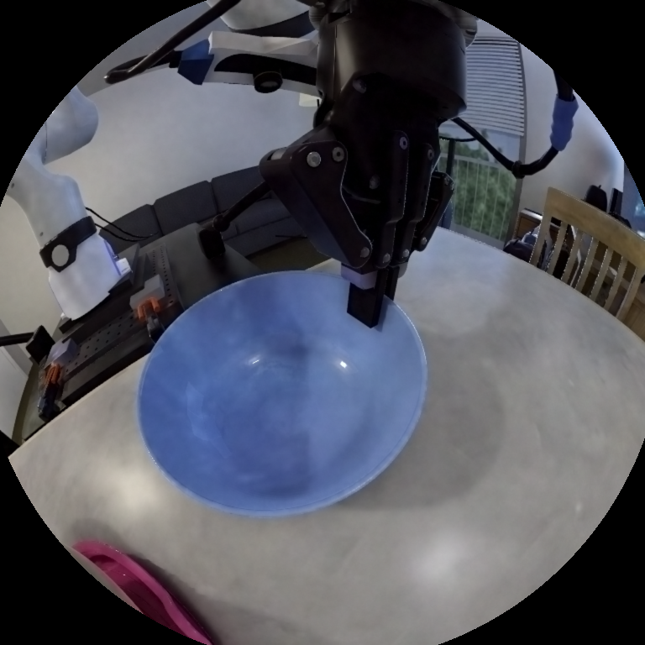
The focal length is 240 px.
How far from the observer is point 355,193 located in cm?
9.8

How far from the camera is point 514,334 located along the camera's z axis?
18.8 cm

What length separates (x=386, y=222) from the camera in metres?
0.098

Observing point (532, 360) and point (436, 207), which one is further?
point (532, 360)

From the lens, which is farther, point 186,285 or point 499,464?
point 186,285

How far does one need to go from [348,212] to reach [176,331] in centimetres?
12.5

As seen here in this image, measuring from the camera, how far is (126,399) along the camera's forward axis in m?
0.175

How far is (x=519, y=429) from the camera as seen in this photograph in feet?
0.394

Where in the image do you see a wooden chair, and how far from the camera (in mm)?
(561, 210), 397 mm

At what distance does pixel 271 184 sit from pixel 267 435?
14.6 cm

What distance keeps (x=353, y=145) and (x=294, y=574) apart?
0.210 meters

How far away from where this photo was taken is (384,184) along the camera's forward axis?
87 millimetres

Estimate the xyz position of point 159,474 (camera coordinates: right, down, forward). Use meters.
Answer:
(-0.124, 0.116, 0.122)

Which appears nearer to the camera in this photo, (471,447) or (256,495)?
(256,495)

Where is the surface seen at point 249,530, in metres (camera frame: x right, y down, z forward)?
(-0.044, 0.126, 0.099)

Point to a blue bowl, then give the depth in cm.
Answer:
[232, 383], 16.5 cm

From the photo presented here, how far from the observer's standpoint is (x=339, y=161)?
0.228 ft

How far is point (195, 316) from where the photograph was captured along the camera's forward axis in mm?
145

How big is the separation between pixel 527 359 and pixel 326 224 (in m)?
0.222
